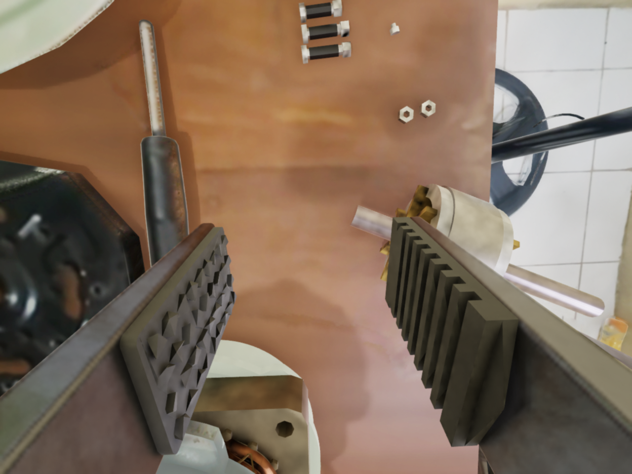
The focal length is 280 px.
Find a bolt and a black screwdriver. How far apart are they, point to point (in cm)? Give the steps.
Bolt: at (342, 51), depth ≈ 13.7 cm
Black screwdriver: at (163, 207), depth ≈ 13.1 cm
Difference in the image plane ≈ 11.5 cm
Depth difference = 13.7 - 13.1 = 0.6 cm
Total distance = sqrt(difference in the image plane^2 + depth difference^2) = sqrt(11.5^2 + 0.6^2) = 11.5 cm
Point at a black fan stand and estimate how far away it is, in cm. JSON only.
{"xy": [537, 139], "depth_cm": 56.0}
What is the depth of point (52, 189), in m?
0.134
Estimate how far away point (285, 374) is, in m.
0.124
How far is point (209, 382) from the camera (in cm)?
12.1
